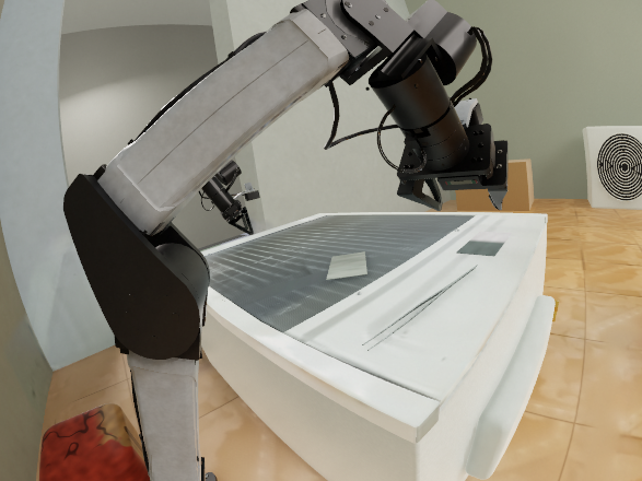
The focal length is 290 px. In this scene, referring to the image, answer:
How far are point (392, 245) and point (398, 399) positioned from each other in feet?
1.05

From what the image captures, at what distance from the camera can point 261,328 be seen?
0.26m

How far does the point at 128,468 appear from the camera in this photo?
0.27 m

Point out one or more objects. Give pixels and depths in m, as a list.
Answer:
- grey rectangular plate [336, 268]: 0.382 m
- long thin strips [434, 295]: 0.250 m

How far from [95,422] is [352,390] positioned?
53.9 cm

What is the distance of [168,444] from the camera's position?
186mm

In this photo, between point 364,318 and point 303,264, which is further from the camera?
point 303,264

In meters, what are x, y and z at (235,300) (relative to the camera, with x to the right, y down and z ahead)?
(-0.106, 0.074, 0.343)

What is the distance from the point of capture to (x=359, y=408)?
15.2 centimetres

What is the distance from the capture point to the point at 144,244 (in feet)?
0.47

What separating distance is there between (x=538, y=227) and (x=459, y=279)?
23.1cm

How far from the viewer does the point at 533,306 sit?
36.4cm

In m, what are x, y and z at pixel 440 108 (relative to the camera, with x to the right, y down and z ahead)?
(0.100, -0.109, 0.210)

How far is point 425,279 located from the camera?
29.5 centimetres

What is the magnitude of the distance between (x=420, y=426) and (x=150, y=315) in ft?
0.54

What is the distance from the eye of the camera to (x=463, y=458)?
8.64 inches

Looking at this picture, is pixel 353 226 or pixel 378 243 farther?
pixel 353 226
